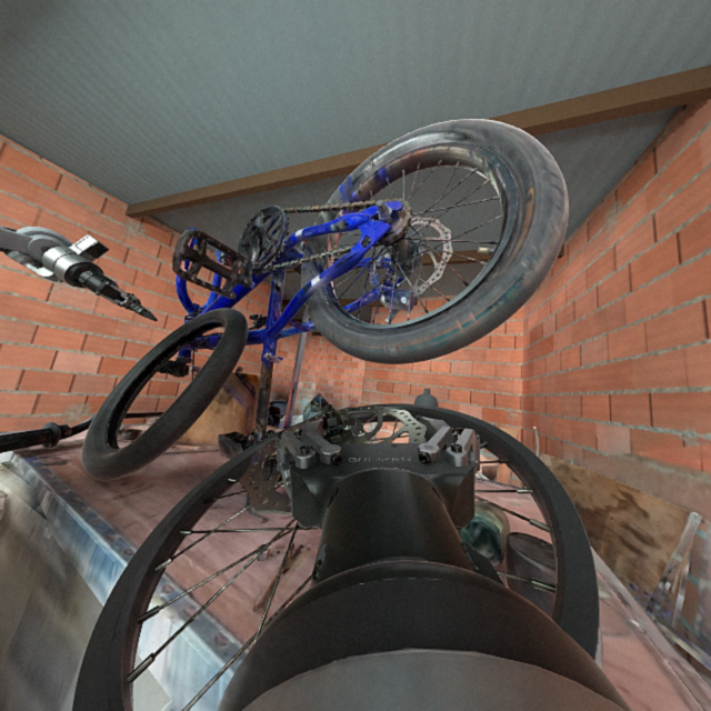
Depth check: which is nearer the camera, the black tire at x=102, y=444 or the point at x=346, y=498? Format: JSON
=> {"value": "point at x=346, y=498"}
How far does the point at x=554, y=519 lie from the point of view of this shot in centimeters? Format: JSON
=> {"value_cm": 12.5}
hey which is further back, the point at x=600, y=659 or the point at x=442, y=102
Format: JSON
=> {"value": "point at x=442, y=102"}
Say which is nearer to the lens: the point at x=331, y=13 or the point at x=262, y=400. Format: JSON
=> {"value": "point at x=262, y=400"}
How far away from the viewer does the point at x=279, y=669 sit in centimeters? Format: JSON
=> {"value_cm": 2.9}
